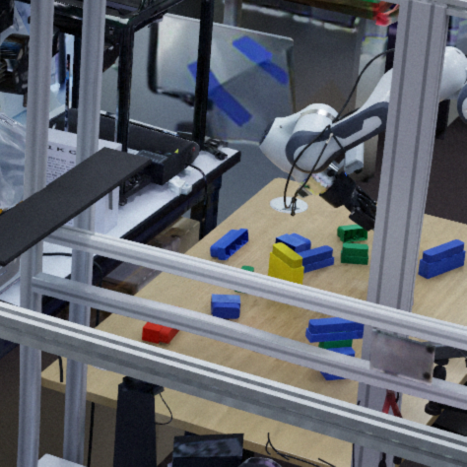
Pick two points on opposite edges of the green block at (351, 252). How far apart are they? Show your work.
Actual size ≈ 6.3 cm
Edge pixels: (340, 252), (368, 254)
Size in pixels = √((368 - 340)² + (254 - 252)²) = 28 px
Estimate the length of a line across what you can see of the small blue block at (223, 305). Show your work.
Actual size ≈ 6.4 cm
Edge pixels: (210, 305), (240, 307)
Size in pixels = √((240 - 210)² + (307 - 305)²) = 30 px
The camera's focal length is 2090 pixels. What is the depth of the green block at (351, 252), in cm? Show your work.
Depth = focal length × actual size / size in pixels = 2090 × 6.3 / 28 = 470.2 cm
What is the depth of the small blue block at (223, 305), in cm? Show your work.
Depth = focal length × actual size / size in pixels = 2090 × 6.4 / 30 = 445.9 cm
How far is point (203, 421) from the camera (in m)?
4.177
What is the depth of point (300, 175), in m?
4.556
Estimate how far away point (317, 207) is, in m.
5.147
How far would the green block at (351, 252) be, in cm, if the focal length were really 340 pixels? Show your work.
Depth = focal length × actual size / size in pixels = 340 × 6.3 / 28 = 76.5 cm
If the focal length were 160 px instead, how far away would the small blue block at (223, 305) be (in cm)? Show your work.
Depth = focal length × actual size / size in pixels = 160 × 6.4 / 30 = 34.1 cm
